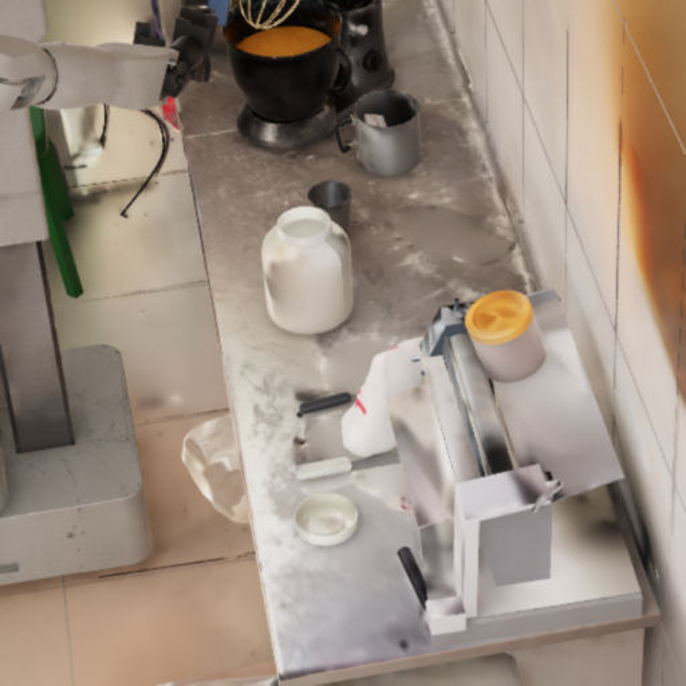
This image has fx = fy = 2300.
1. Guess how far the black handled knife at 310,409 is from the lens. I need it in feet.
approximately 12.5 feet
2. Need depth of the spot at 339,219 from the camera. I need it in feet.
approximately 13.5 feet
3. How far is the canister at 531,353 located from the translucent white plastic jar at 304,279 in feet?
approximately 1.7 feet
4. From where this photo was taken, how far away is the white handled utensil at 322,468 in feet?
approximately 12.1 feet
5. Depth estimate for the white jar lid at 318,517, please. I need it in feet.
approximately 11.9 feet
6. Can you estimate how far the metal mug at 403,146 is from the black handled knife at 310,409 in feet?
approximately 2.3 feet
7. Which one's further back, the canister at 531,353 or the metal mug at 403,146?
the metal mug
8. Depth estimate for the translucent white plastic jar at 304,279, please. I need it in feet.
approximately 12.8 feet
